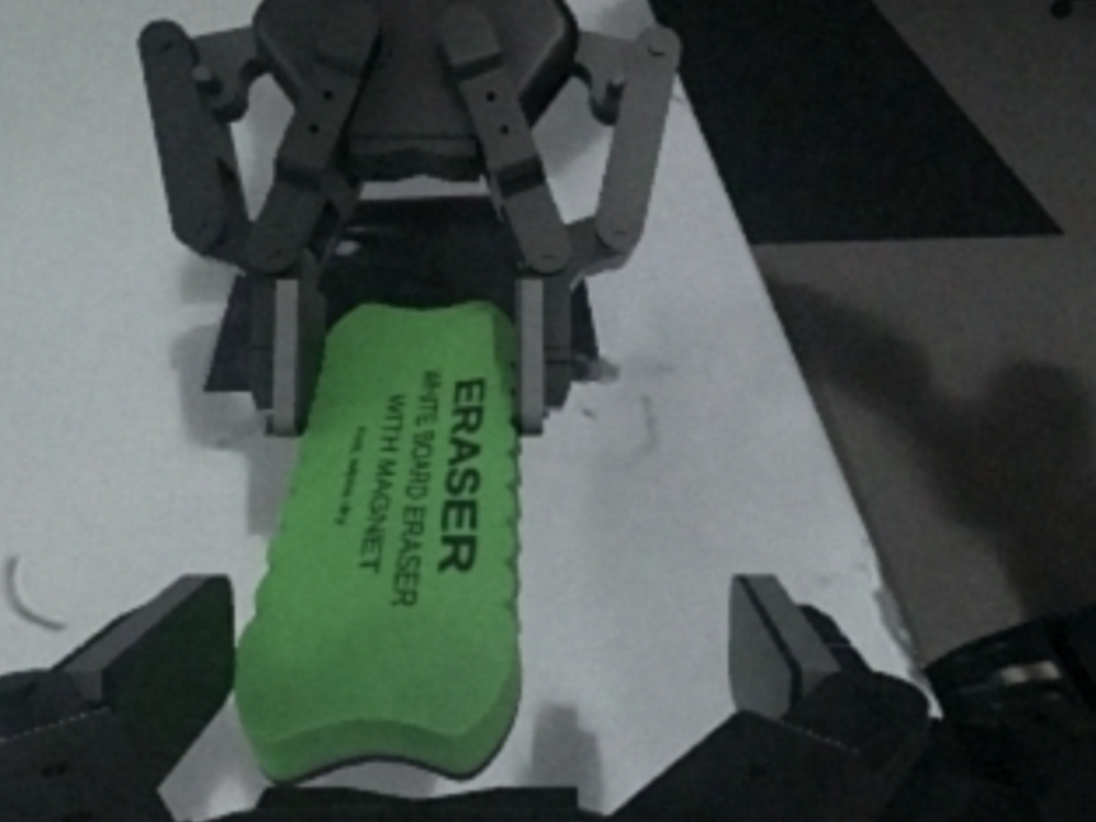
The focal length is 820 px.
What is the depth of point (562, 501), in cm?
28.1
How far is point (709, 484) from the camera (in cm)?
28.7
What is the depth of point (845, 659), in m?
0.115
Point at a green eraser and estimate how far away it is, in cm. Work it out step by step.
Pixel: (432, 603)
Opposite edges: (269, 543), (520, 543)
Size in the image = 520 - 269 = 251 px
Real size ≈ 5.3 cm
Depth = focal length × real size / size in the image = 820 × 5.3 / 251 = 17.3 cm
